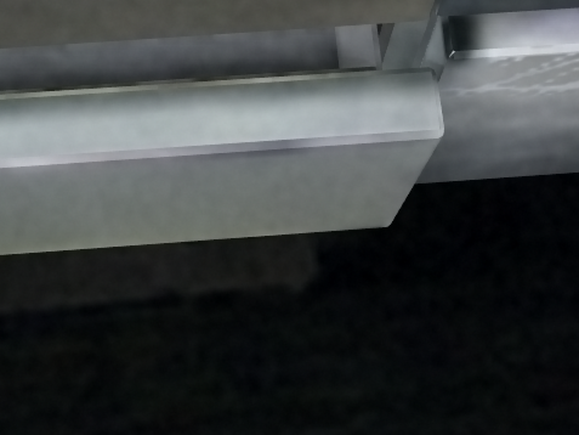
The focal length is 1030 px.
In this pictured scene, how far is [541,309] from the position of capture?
0.58m

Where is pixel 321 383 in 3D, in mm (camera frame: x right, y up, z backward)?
(17, -90, -566)

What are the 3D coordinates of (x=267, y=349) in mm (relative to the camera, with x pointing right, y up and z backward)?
(-12, -72, -570)

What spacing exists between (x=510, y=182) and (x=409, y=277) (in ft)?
0.27

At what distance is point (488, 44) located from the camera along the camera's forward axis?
35.3 centimetres

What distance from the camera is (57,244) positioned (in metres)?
0.46

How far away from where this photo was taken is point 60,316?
571mm

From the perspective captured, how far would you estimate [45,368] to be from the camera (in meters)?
0.56

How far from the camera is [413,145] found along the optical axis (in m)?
0.35

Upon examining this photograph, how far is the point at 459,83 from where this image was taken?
1.226 ft

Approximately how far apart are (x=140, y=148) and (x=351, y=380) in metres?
0.27

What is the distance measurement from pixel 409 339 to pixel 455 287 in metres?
0.04

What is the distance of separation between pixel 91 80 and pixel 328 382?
8.25 inches

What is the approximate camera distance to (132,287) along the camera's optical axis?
0.58 metres

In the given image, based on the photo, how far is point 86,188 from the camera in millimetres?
372

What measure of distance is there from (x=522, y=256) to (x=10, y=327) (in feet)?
0.95

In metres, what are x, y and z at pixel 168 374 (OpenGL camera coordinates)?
(-0.066, -0.085, -0.565)
